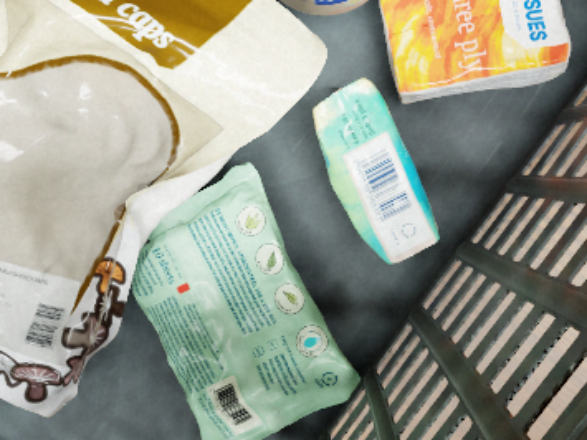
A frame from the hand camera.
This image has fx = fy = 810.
The light green wet wipes pack at pixel (243,343) — depth? Use cm.
36.5 centimetres
Camera distance of the small teal pack at pixel (346,121)? Use cm.
32.8 centimetres
Compute the depth of the orange tissue pack at pixel (447,28) in camera coordinates. Use cm.
34.5 centimetres
Can you see whether the point at (429,222) or the point at (101,417) is farther from the camera?
the point at (101,417)
Give the 3D distance separating the small teal pack at pixel (346,121) and the point at (429,222). Use cm.
5.2 centimetres
what depth is the point at (465,202) at
Use cm.
37.3 centimetres
Estimate how far from the lens the point at (91,245) is. Use cm.
34.7 centimetres
What depth would a depth sensor at the camera report for the point at (15,253)? Use cm.
32.4 centimetres
